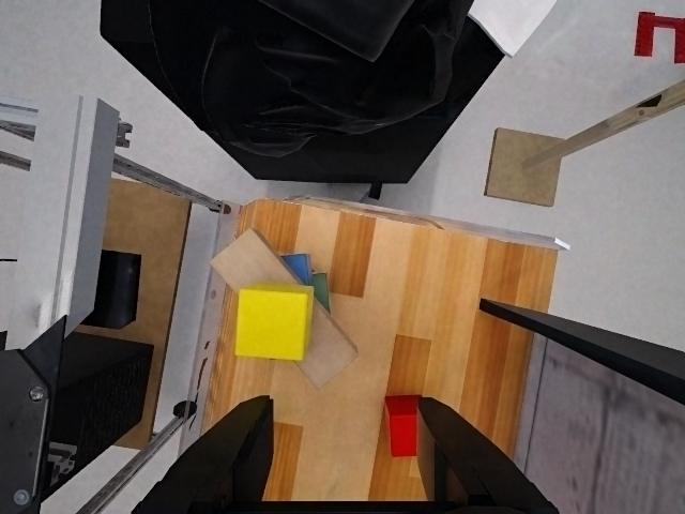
Question: Is the spot at pixel <270, 405> nearer the camera than the blue rectangular block located at <303, 267> is?
Answer: yes

Question: Is the natural wood plank located at <256, 262> nearer the camera than the yellow block located at <283, 315> is?
Answer: no

Question: Is the spot at pixel <439, 509> nearer the camera than the spot at pixel <361, 412> is?
Answer: yes

Question: Is the spot at pixel <247, 233> nearer the camera than the spot at pixel <411, 326> is?
Answer: yes

Question: Is the spot at pixel <106, 346> nearer the camera than the spot at pixel <498, 257> is?
Answer: no

